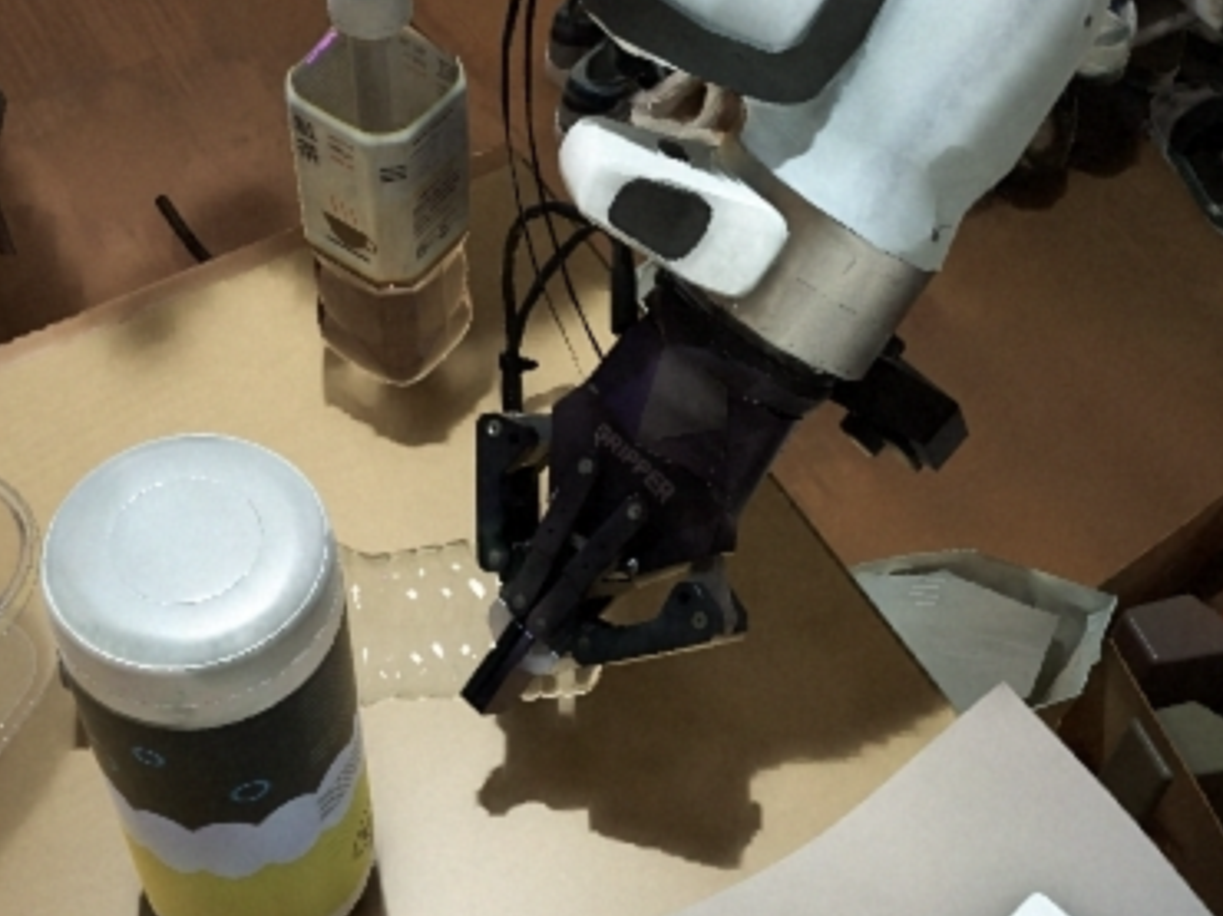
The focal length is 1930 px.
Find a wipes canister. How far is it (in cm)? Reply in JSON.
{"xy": [242, 715], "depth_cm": 55.8}
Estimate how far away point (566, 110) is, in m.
1.94
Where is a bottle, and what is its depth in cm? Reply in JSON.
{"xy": [368, 216], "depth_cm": 76.9}
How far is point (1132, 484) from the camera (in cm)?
180.8
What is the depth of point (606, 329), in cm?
89.4
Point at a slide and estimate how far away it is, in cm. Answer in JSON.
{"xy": [1211, 117], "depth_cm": 203.3}
